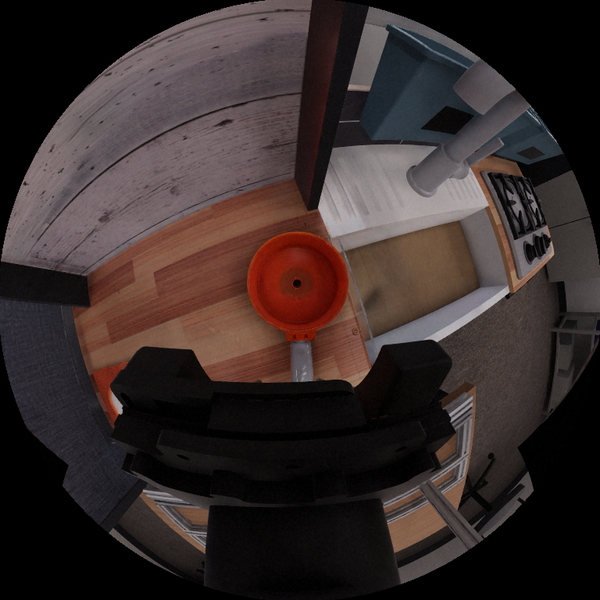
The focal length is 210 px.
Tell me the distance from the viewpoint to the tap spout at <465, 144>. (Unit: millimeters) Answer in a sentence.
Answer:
In this image, the depth of the tap spout at <465, 144> is roughly 119 millimeters.
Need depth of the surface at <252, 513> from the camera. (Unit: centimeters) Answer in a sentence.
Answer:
The surface at <252, 513> lies at roughly 2.9 centimeters from the camera.
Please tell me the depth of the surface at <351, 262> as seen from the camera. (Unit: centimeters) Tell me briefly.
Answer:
The depth of the surface at <351, 262> is 32.3 centimeters.
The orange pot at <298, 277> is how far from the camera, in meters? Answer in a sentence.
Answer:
The orange pot at <298, 277> has a depth from the camera of 0.206 meters.
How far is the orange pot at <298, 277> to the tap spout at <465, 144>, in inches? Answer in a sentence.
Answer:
The actual distance between the orange pot at <298, 277> and the tap spout at <465, 144> is close to 9.2 inches.
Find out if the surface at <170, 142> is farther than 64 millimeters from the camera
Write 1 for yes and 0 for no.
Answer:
1
